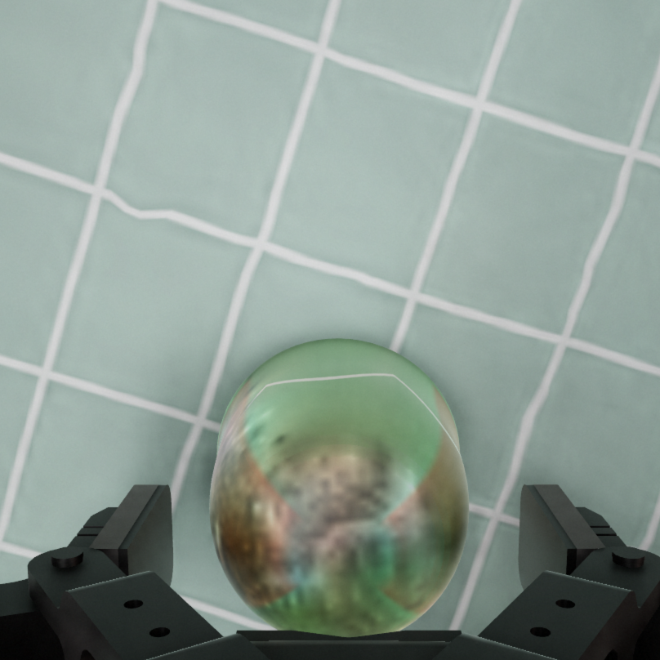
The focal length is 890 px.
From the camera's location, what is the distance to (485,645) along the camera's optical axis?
99 mm

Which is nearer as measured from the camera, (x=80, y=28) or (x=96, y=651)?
(x=96, y=651)

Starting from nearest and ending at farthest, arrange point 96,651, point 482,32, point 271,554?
point 96,651 < point 271,554 < point 482,32

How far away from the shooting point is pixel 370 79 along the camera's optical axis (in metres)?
0.206

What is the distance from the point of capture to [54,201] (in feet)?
0.698

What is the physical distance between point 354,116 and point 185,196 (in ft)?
0.143

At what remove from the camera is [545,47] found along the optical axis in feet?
0.674

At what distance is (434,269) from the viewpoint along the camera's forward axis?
21.2cm

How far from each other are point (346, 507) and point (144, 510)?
0.038 m

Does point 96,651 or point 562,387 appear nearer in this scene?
point 96,651

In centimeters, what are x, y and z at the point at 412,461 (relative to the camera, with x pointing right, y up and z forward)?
(1.5, -2.4, 16.4)

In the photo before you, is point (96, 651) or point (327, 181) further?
point (327, 181)

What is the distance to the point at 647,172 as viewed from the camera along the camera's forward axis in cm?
21.0

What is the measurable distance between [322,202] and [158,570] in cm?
9.1

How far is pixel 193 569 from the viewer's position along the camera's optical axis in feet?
0.744

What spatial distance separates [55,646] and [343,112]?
0.426ft

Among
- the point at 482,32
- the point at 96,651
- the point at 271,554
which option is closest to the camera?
the point at 96,651

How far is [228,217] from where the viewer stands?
0.212m

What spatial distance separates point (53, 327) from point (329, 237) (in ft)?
0.232

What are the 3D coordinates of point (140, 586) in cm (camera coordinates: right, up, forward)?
(-2.6, -3.5, 12.0)

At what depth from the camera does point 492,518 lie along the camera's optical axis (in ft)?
0.730

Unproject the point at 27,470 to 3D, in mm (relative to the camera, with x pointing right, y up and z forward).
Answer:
(-76, -35, 223)

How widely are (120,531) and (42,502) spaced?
0.255ft
